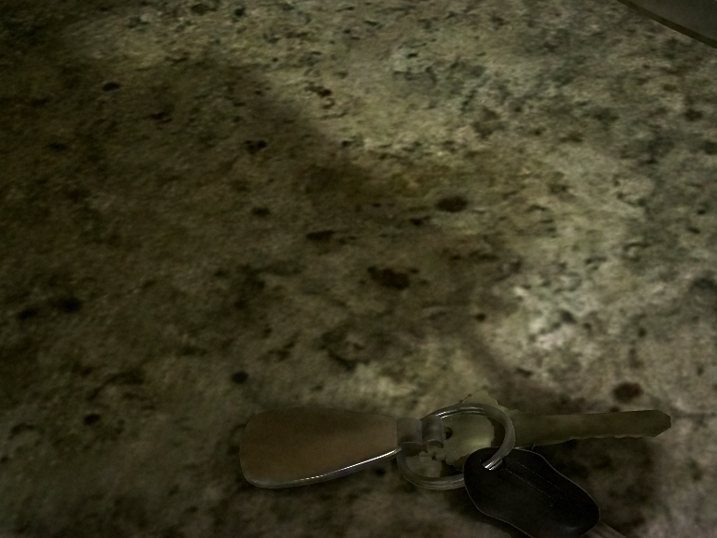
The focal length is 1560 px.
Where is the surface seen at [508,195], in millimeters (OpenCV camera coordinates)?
(42, -20, 436)

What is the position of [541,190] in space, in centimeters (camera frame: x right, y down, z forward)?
(5.1, -2.2, 43.7)

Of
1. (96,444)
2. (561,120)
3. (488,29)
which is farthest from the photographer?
(488,29)

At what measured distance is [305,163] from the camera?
17.90 inches

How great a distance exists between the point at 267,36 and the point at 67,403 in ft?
0.588

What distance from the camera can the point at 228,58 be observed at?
50.6 cm

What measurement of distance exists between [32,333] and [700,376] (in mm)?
168

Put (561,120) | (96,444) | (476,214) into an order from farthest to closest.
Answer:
(561,120), (476,214), (96,444)

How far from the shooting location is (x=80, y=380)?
1.265 feet

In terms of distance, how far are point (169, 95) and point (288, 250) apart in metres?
0.093

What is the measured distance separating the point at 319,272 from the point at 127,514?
9.4cm

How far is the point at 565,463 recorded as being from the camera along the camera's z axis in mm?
352

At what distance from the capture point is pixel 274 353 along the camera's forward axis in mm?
389

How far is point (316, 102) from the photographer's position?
0.481 metres

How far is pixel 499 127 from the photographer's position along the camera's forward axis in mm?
463

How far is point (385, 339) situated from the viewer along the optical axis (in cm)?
39.0

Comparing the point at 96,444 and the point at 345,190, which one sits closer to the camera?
the point at 96,444

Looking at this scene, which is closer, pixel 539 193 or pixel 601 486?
pixel 601 486

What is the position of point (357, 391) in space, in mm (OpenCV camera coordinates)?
(0, 30, 376)

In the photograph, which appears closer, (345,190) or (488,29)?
(345,190)

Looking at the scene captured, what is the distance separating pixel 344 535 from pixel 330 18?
0.232m

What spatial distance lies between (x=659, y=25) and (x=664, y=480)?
204mm

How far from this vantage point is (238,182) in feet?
1.474
